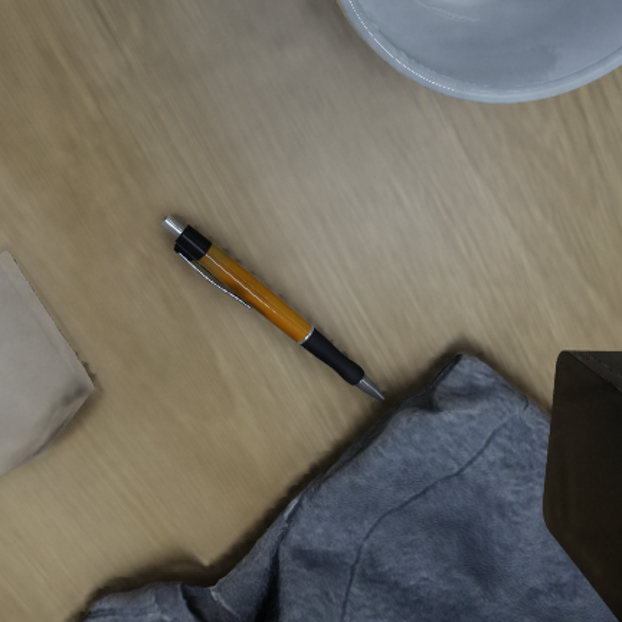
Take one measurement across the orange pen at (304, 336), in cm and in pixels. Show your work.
Actual size ≈ 13.8 cm
Edge pixels: (161, 222), (384, 400)
Apparent size = √((384 − 161)² + (400 − 222)²) = 285 px
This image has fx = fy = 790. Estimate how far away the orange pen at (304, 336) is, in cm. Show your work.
Distance from the camera = focal length × actual size / apparent size = 790 × 13.8 / 285 = 38.3 cm
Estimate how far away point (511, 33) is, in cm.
30.6
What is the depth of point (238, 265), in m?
0.364
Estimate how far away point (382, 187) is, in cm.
35.4
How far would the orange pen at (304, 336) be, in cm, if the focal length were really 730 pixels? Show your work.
Distance from the camera = focal length × actual size / apparent size = 730 × 13.8 / 285 = 35.3 cm
